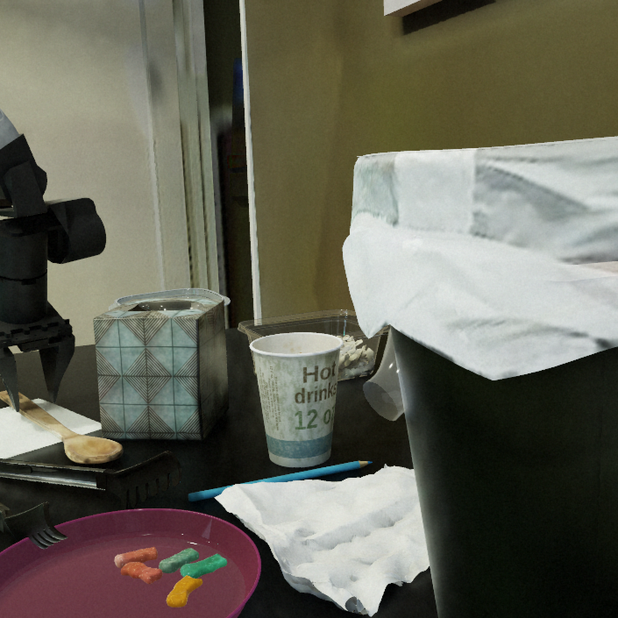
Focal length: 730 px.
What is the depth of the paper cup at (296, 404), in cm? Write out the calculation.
True size ≈ 13.5 cm
Opposite edges: (296, 332), (296, 467)
Size in the image = 467 − 332 = 135 px
Depth = focal length × true size ÷ size in the image = 730 × 13.5 ÷ 135 = 73.0 cm
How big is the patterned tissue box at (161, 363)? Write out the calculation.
True size ≈ 16.2 cm
Opposite edges: (158, 298), (165, 441)
Size in the image = √((165 − 158)² + (441 − 298)²) = 143 px
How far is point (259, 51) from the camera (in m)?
1.832
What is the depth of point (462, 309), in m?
0.262
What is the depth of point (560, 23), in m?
0.879
